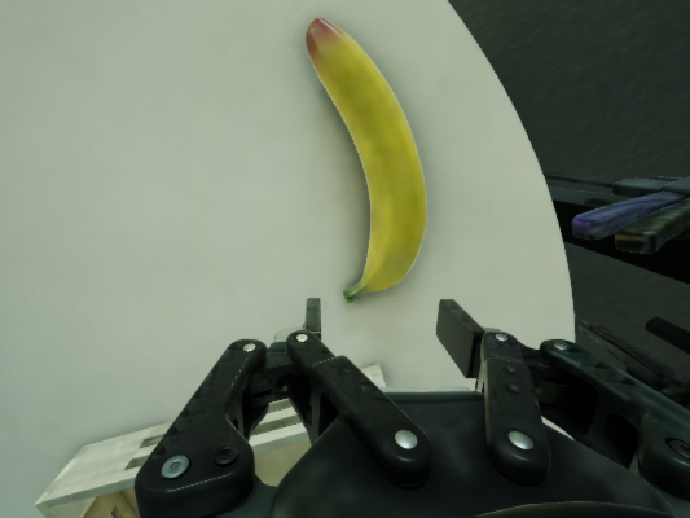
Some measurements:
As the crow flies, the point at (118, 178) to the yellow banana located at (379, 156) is eighteen centimetres.
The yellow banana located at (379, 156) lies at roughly twenty centimetres from the camera.
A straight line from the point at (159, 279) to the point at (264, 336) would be nine centimetres long.
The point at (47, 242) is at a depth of twenty-three centimetres.
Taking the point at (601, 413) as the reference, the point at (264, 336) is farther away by sixteen centimetres.
